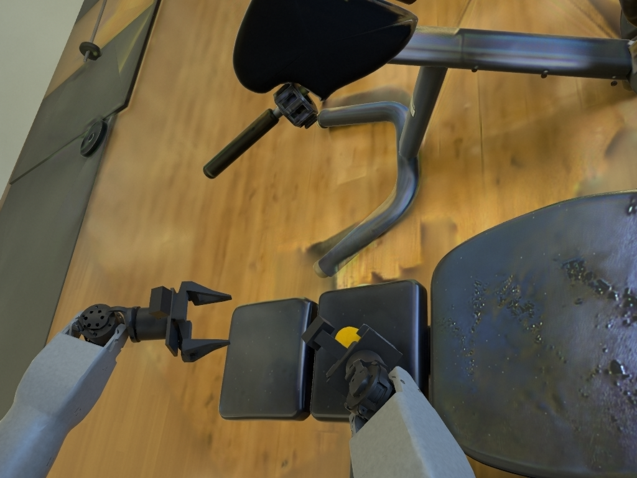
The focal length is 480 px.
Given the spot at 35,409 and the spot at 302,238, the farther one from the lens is the spot at 302,238.
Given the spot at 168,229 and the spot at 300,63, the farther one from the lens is the spot at 168,229.
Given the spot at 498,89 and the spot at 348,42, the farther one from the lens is the spot at 498,89.
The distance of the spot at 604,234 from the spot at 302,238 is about 45.5 inches.
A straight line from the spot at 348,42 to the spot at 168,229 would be 64.7 inches long.
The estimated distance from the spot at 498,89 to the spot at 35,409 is 54.4 inches.
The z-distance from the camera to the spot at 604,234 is 26.2 inches.
